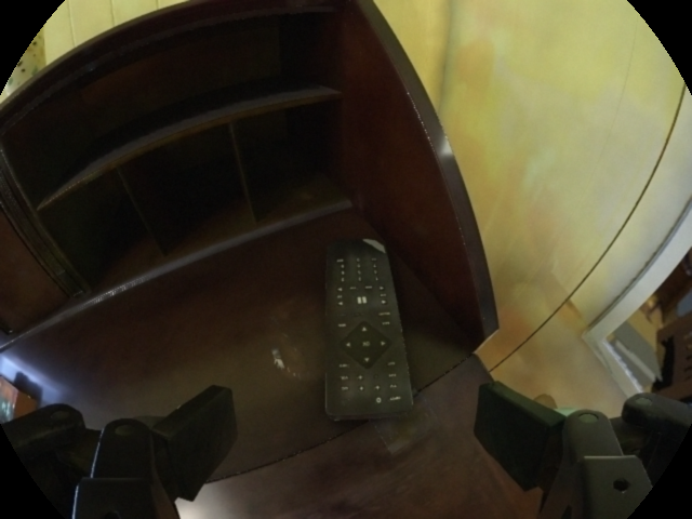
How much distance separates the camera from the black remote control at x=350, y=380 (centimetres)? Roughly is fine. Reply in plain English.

That's 16cm.

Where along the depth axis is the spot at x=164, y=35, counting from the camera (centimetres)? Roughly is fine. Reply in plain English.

About 12cm from the camera.

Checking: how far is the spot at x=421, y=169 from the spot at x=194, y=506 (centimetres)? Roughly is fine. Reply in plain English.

About 31cm, straight-line.

